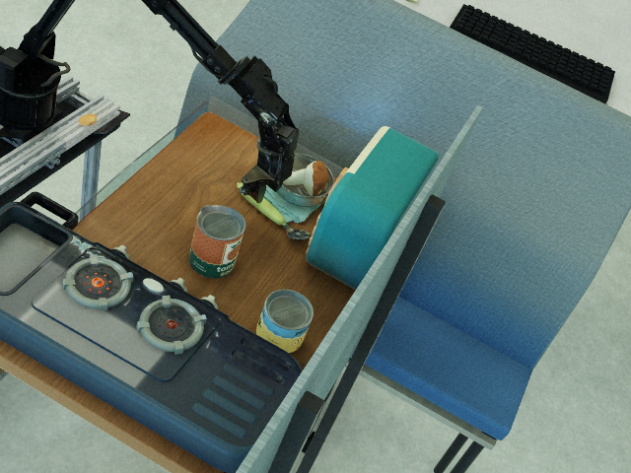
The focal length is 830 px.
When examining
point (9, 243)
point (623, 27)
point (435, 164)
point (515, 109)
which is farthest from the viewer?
point (623, 27)

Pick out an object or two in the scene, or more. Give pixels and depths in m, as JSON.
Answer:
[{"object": "toy food", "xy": [316, 172], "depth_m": 1.307}, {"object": "dark blue toy stove", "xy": [17, 280], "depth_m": 1.073}, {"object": "tomato can", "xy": [210, 244], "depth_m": 1.125}, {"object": "spoon", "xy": [273, 212], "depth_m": 1.275}]

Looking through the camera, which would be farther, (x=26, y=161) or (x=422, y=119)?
(x=422, y=119)

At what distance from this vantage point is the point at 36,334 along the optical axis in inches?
39.00

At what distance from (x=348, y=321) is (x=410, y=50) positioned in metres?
0.728

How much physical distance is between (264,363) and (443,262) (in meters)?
0.518

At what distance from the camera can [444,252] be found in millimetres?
1451

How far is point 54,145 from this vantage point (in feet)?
4.172

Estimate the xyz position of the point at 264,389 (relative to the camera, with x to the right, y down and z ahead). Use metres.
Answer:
(-0.062, 0.186, 1.014)

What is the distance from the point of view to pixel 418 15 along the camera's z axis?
1.492 m

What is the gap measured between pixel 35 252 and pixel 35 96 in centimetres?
25.6

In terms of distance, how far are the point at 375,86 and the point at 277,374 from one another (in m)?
0.633

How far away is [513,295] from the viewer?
143.5 cm

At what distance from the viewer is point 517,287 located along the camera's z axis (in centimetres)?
142.6

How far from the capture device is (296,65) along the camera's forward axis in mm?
1484

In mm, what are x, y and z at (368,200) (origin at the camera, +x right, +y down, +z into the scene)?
(72, -49, 1133)

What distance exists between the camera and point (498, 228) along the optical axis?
1.402 meters

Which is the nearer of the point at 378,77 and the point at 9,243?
the point at 9,243
